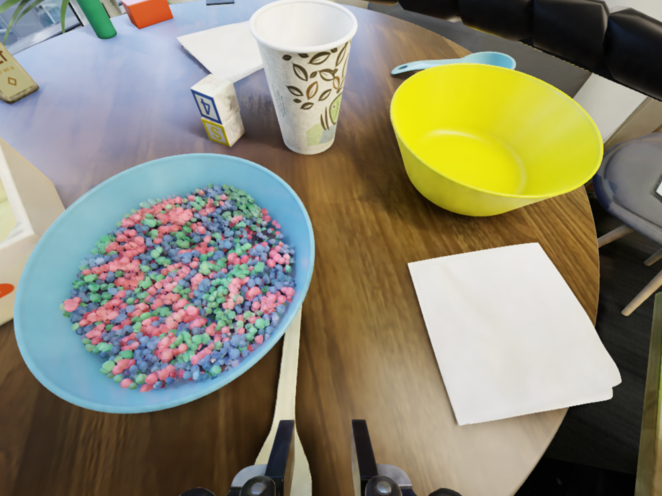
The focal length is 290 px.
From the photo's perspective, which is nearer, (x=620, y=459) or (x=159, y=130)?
(x=159, y=130)

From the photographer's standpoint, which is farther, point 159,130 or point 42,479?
point 159,130

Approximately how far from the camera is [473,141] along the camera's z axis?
33.0 centimetres

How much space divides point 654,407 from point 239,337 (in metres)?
0.575

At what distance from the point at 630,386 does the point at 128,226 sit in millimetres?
1759

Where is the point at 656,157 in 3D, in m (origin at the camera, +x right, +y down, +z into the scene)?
(1.281, -0.357, 1.173)

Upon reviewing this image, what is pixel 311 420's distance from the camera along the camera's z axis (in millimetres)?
196

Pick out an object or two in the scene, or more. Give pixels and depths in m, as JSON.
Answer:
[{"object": "yellow bowl", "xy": [491, 161], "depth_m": 0.315}, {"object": "blue bowl", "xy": [38, 302], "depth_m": 0.170}, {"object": "cup", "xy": [286, 39], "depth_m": 0.278}]

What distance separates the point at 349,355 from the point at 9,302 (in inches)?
9.96

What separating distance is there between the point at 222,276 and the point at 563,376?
250mm

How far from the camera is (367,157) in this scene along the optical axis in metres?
0.321

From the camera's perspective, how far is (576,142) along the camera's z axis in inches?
10.26

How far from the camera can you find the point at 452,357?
21.5 cm

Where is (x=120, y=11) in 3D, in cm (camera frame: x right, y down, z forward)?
(-54.2, -60.9, 73.6)

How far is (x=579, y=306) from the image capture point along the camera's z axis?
0.237 meters

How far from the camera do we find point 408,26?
474 millimetres

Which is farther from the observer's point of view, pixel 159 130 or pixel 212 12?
pixel 212 12

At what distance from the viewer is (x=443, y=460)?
0.614 feet
